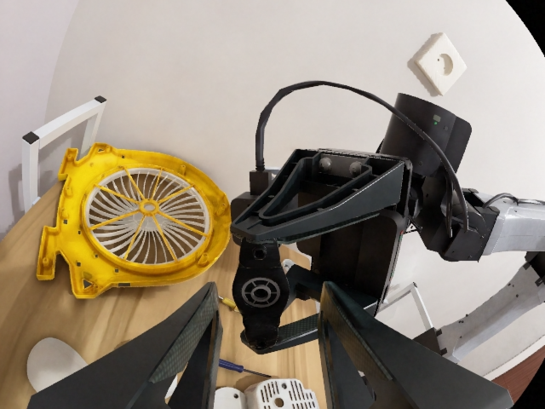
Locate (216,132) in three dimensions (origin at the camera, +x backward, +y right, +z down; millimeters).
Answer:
(-378, -90, -116)

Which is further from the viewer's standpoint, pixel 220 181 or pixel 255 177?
pixel 220 181

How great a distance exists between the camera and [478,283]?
71.2 centimetres

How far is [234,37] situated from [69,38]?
11.89 inches

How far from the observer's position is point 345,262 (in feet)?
0.50

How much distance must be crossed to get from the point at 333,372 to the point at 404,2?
44.3 cm

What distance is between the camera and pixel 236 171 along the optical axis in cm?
42.2

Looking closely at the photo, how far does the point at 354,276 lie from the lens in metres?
0.15

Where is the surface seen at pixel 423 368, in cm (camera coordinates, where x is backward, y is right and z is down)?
(-3.7, 3.2, 3.5)

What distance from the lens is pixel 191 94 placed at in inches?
13.33

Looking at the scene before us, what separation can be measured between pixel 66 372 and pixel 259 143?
0.27m

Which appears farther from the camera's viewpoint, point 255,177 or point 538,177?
point 538,177

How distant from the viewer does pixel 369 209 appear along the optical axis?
10.0cm

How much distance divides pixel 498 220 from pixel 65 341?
17.28 inches

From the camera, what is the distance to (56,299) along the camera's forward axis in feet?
0.57

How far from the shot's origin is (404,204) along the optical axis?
13.0cm

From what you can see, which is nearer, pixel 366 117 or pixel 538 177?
pixel 366 117
